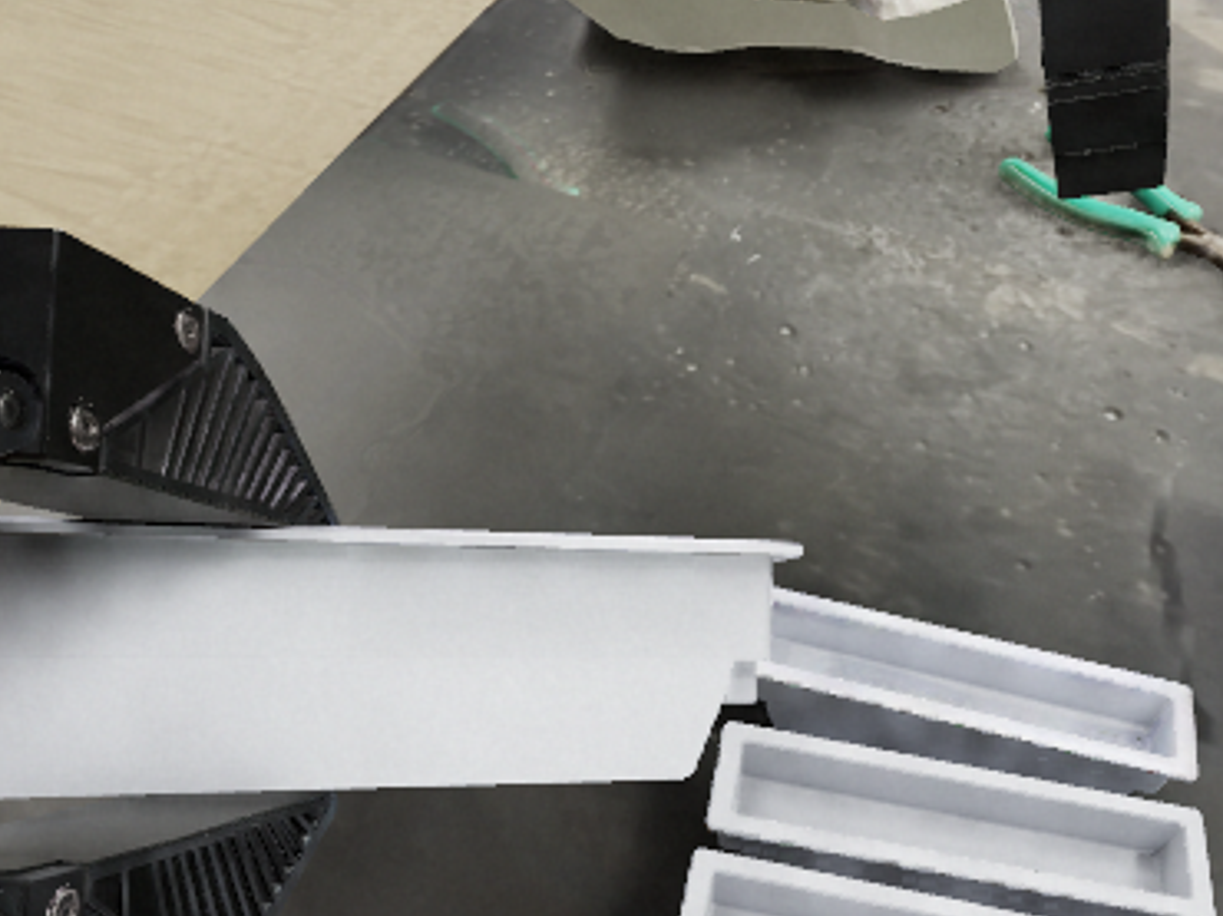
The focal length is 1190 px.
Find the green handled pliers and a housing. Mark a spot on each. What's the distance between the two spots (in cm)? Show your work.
Green handled pliers: at (1181, 223), depth ≈ 59.4 cm
Housing: at (361, 666), depth ≈ 17.9 cm
Offset in the image plane ≈ 33.3 cm
Depth offset = 59.4 − 17.9 = 41.5 cm
Total distance = √(offset in the image plane² + depth offset²) = √(33.3² + 41.5²) = 53.2 cm
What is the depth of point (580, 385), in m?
0.473
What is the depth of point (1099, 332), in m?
0.541
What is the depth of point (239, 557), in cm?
17.5
